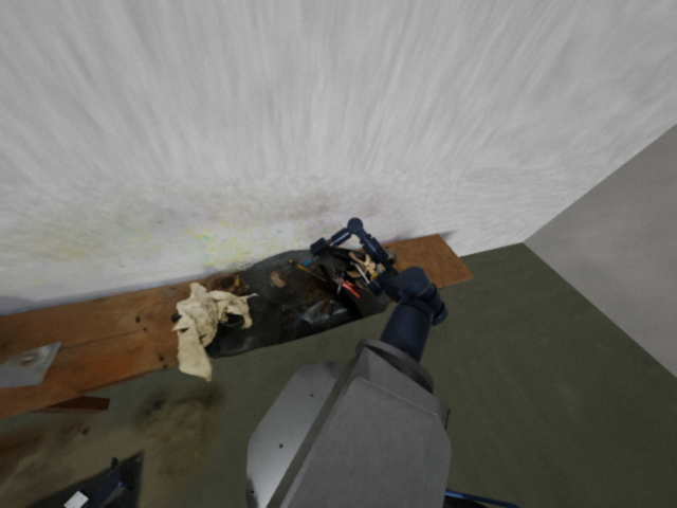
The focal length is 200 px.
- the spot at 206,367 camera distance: 76.1cm.
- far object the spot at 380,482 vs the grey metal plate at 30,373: The grey metal plate at 30,373.
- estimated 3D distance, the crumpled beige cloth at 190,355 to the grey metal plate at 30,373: 51.5cm.
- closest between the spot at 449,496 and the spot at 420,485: The spot at 420,485.
